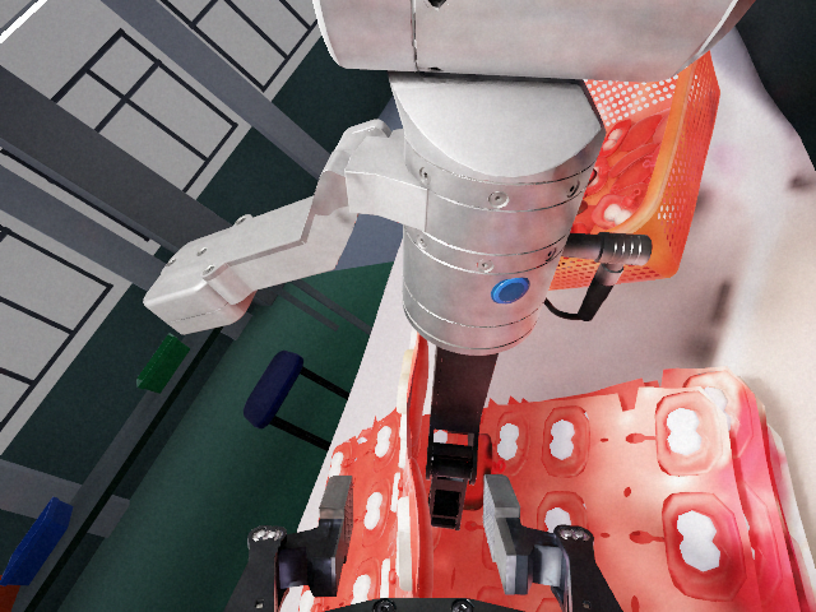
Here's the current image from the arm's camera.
**The orange basket at 663,254 is the target. How far do I shift sideways and vertically to align? Measure in m. Just the number. Count right and up as positive.**
[+0.20, +0.07]

**The surface at 684,324 is the target. How far do I shift sideways and vertically to align? Measure in m. Just the number. Count right and up as positive.**
[+0.21, +0.02]

**The surface at 343,190 is the target. How far do I shift sideways and vertically to align? Measure in m. Just the number. Positive means right and up.**
[-0.02, +0.10]

**In this image, how far are the gripper's fingertips from the surface at 788,487? Measure in m. Just the number.**
0.21

